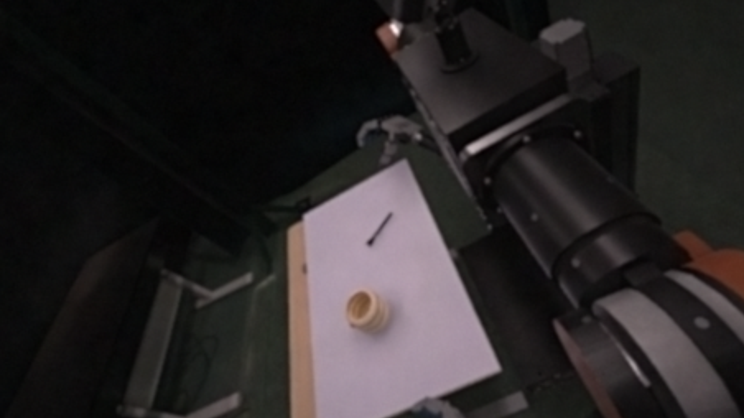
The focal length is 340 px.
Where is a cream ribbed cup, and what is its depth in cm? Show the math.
Location: (371, 315)
Opposite edges: (347, 301), (388, 322)
Size in pixels = sqrt((388 - 347)**2 + (322 - 301)**2) = 46 px
Actual size ~ 12.9 cm
Depth = focal length * actual size / size in pixels = 340 * 12.9 / 46 = 95.3 cm
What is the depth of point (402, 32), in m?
0.892
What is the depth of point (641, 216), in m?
0.366
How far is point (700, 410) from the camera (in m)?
0.255
